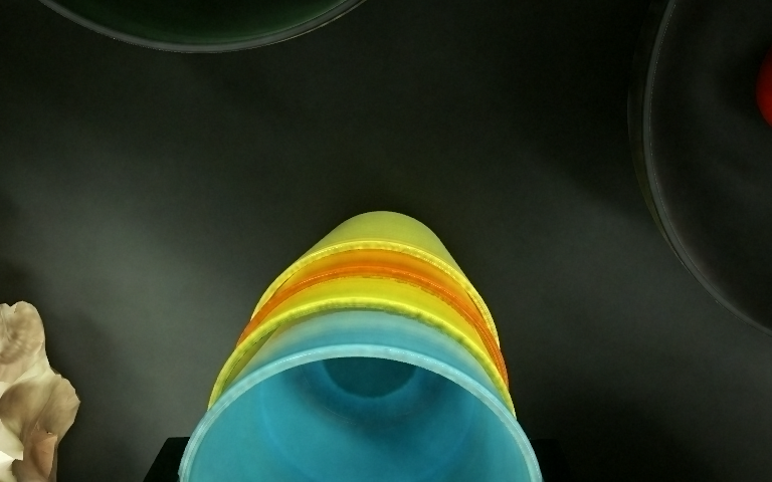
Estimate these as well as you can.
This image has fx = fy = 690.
distance, fingertips to the yellow cup at (360, 236): 2.6 inches.
